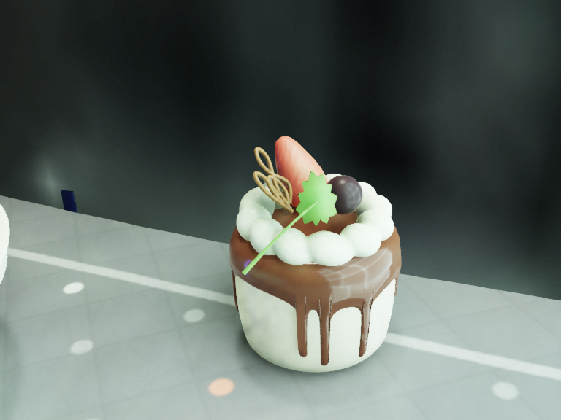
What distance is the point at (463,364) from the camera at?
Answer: 238 millimeters.
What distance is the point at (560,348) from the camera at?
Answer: 244 millimeters.
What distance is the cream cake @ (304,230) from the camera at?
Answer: 235 millimeters.
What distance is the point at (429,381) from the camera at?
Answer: 231 millimeters.
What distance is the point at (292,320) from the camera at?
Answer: 223 millimeters.
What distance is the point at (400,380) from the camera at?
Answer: 233 millimeters.
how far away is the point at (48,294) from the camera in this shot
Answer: 291 millimeters.
